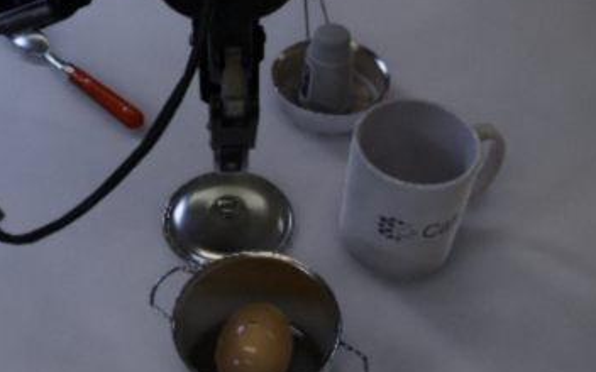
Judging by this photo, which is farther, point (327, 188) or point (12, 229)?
point (327, 188)

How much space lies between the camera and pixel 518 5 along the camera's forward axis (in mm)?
753

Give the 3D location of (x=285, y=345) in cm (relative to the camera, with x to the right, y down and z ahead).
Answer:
(-0.8, 9.5, 44.4)

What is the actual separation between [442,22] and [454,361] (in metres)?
0.36

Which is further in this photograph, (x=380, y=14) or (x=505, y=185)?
(x=380, y=14)

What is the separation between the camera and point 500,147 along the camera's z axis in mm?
518

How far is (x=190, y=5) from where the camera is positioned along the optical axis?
0.36 metres

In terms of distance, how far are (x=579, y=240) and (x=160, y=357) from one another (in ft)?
1.03

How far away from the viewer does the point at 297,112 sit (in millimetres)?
609

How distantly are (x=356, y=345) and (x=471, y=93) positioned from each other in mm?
276

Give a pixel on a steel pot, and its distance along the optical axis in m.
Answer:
[190,308], 0.445 m

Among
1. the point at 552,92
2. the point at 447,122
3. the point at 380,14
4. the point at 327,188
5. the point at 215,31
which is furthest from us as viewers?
the point at 380,14

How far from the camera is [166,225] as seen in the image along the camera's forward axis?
54.2cm

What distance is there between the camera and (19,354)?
47.1 cm

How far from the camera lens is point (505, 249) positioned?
54.9cm

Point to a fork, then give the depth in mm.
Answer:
(109, 102), 611 mm

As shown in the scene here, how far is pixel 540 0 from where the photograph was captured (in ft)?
2.50

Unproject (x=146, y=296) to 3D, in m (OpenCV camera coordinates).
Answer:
(-0.103, 0.075, 0.504)

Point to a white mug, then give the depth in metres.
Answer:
(407, 173), 0.557 metres

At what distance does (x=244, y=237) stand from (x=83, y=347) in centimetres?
13.2
